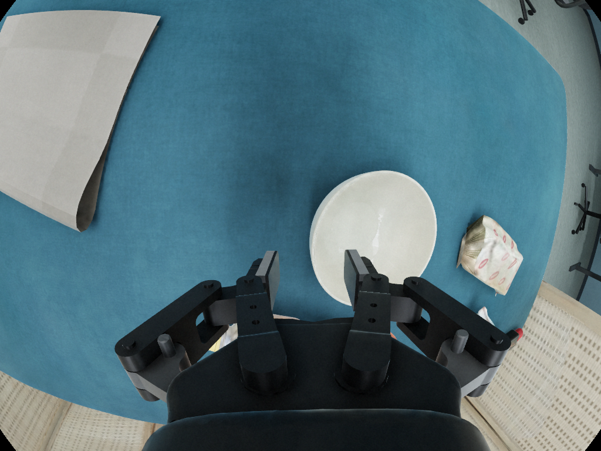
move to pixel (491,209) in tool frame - Right: 0.267 meters / up: 0.010 meters / forward: 0.155 meters.
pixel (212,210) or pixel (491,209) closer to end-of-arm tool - Pixel (212,210).
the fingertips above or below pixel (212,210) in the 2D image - Below.
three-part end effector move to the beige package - Right: 0.262 meters / down: 0.056 meters / forward: 0.115 meters.
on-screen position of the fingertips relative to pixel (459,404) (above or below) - Above.
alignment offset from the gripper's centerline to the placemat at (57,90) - Left: 0.256 meters / up: 0.161 meters.
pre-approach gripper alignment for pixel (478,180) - Right: 0.227 meters / up: 0.051 meters.
